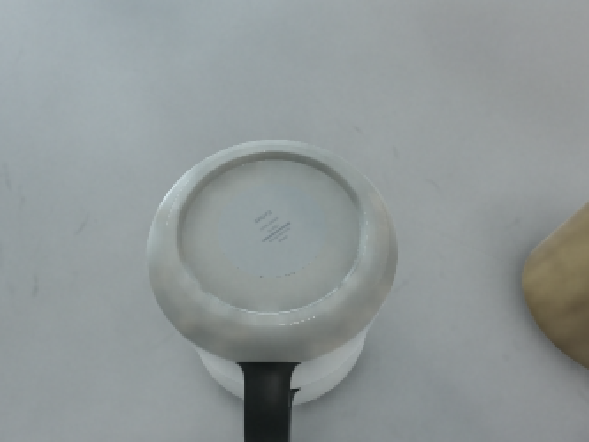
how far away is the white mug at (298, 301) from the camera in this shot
0.118 metres

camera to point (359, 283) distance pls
0.118 metres

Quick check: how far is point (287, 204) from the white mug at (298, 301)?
0.036 metres

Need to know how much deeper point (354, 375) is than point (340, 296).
0.074 metres

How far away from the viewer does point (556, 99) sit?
0.295 metres

